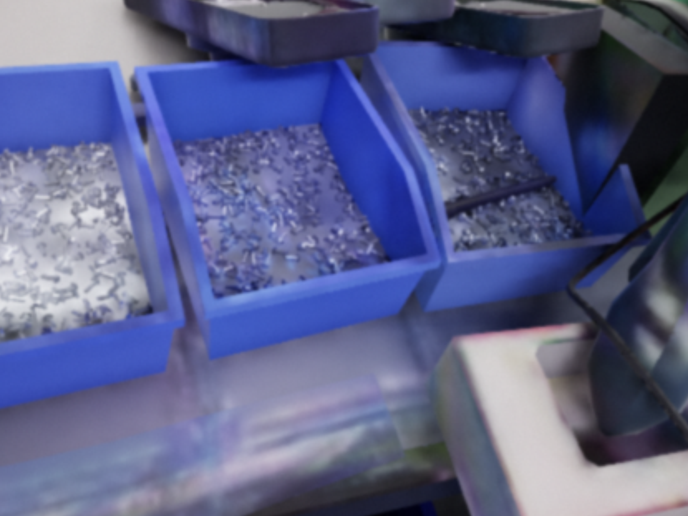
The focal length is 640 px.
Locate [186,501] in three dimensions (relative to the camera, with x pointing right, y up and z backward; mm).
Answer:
(-61, -94, -248)

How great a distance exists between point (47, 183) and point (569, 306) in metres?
0.278

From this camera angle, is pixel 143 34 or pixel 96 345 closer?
pixel 96 345

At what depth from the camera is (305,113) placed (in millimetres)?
364

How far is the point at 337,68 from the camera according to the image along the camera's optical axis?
34.2 cm

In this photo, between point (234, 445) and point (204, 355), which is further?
point (204, 355)

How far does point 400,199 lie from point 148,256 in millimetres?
118

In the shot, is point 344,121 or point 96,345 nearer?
point 96,345

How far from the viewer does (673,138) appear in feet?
1.106

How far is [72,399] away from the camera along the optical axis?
0.265 metres

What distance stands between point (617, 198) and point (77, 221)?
27.4cm

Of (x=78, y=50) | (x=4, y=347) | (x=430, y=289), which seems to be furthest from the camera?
(x=78, y=50)

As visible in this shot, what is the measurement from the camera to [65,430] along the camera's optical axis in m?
0.256

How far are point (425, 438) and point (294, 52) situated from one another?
178mm

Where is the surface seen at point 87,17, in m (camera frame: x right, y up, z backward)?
(-0.177, 0.166, -0.437)

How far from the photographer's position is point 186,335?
11.63 inches

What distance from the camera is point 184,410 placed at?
0.272 meters

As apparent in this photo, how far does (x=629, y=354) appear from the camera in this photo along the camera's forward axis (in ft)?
0.851

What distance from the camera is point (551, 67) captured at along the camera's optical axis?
0.387m

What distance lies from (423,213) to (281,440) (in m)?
0.118

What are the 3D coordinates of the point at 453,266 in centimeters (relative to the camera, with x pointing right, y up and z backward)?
(5.0, -0.4, -29.2)

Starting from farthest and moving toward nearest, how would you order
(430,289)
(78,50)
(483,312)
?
(78,50), (483,312), (430,289)

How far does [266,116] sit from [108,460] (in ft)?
0.638
